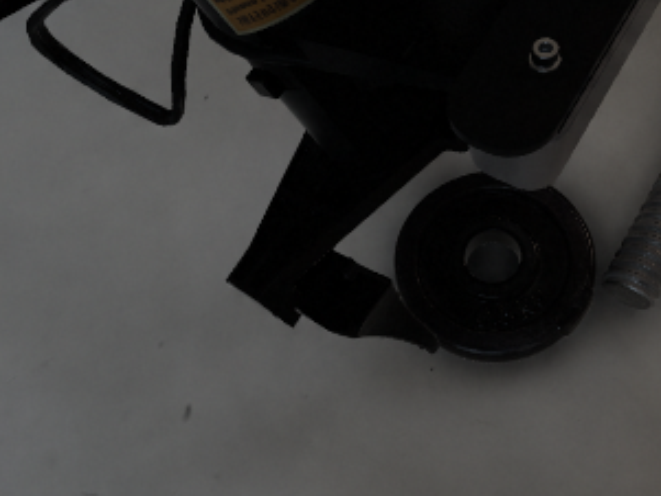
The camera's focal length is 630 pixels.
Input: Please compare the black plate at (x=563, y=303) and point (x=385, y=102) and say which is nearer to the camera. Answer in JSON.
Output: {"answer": "point (x=385, y=102)"}
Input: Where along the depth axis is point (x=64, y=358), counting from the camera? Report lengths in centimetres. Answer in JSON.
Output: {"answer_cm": 33.8}
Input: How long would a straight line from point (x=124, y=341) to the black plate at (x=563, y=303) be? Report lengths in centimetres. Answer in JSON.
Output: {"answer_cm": 21.5}
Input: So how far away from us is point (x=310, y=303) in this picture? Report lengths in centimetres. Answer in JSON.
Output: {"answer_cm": 21.3}
